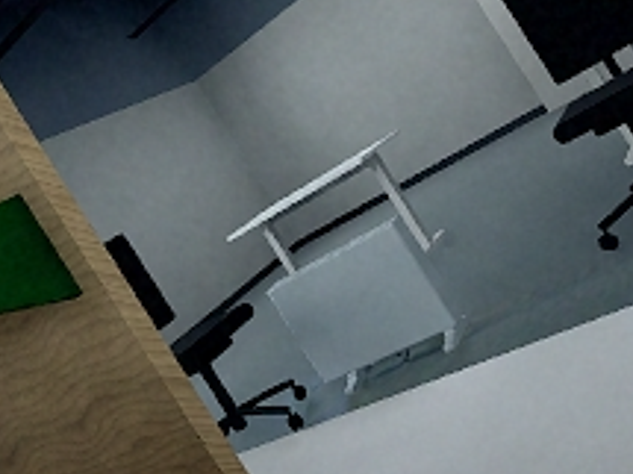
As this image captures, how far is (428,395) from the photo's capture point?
66.7 centimetres

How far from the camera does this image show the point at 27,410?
361 mm

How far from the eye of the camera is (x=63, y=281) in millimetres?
304

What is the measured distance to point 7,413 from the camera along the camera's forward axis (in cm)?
37.0

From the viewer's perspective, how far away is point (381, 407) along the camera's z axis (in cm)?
70.8

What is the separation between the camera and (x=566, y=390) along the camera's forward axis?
53.2cm

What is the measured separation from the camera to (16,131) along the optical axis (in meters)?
0.298
